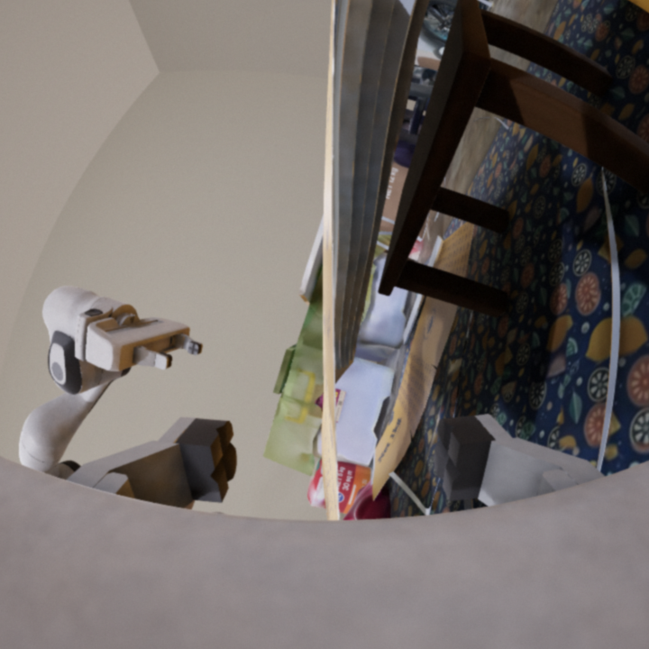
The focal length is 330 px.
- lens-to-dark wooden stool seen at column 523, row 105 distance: 0.17 m
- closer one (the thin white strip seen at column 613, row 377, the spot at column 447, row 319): the thin white strip seen at column 613, row 377
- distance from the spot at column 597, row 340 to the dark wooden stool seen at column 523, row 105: 0.21 m
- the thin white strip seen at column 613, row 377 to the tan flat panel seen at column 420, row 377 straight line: 0.73 m
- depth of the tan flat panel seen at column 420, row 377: 0.91 m
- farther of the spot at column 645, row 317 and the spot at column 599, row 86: the spot at column 599, row 86
